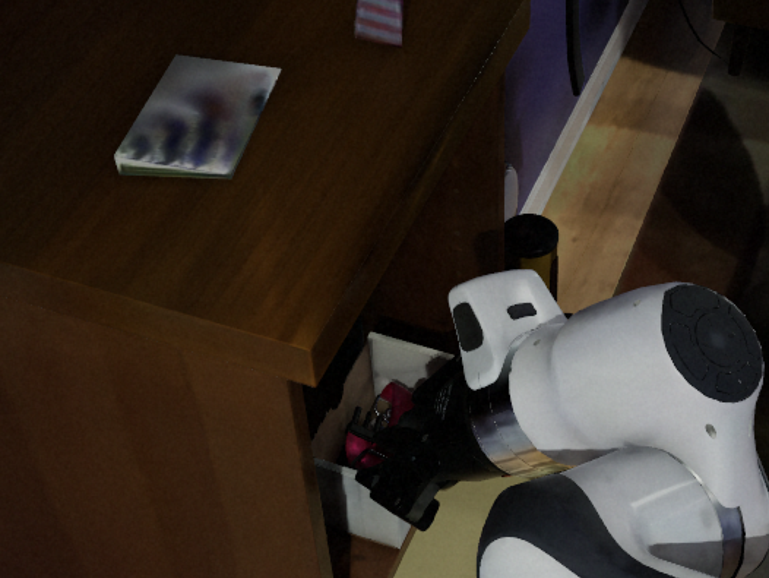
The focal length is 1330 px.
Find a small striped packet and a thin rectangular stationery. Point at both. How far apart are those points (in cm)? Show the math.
Small striped packet: pixel (369, 15), depth ≈ 89.4 cm
Thin rectangular stationery: pixel (206, 113), depth ≈ 84.8 cm
Difference across the image ≈ 12.4 cm
Depth difference = 89.4 − 84.8 = 4.6 cm
Distance = √(difference across the image² + depth difference²) = √(12.4² + 4.6²) = 13.2 cm
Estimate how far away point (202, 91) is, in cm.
86.3
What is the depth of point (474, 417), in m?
0.815
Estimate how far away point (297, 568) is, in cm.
90.3
